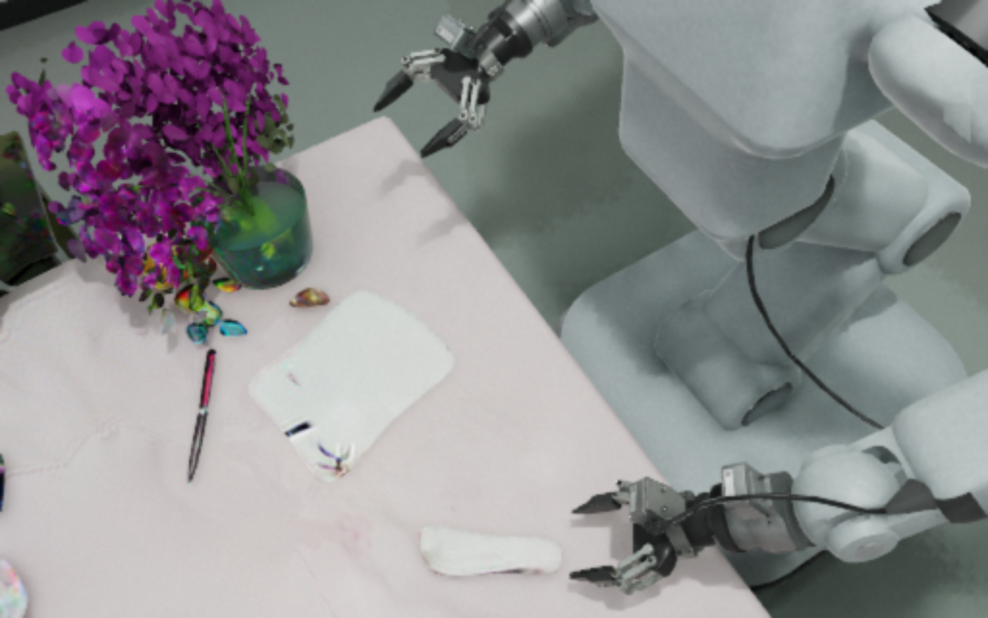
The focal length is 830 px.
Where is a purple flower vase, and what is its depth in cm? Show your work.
Position in the image: (247, 228)
Edges: (123, 29), (212, 275)
Size in the image = √((212 − 123)² + (275 − 29)²) = 262 px
Physical size ≈ 34.8 cm
Distance from the camera = focal length × physical size ÷ size in the image = 830 × 34.8 ÷ 262 = 110.2 cm
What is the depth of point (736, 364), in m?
1.262
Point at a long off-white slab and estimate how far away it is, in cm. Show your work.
Position in the image: (442, 559)
Edges: (420, 550), (561, 550)
Size in the image = 561 − 420 = 141 px
Physical size ≈ 16.8 cm
Distance from the camera = focal length × physical size ÷ size in the image = 830 × 16.8 ÷ 141 = 98.9 cm
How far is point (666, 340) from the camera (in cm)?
134.3
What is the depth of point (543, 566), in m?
0.964
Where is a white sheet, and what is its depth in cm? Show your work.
Position in the image: (321, 385)
Edges: (287, 436), (412, 314)
Size in the image = √((412 − 287)² + (436 − 314)²) = 175 px
Physical size ≈ 24.4 cm
Distance from the camera = focal length × physical size ÷ size in the image = 830 × 24.4 ÷ 175 = 115.7 cm
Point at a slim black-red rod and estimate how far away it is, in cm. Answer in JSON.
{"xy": [209, 371], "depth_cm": 115.4}
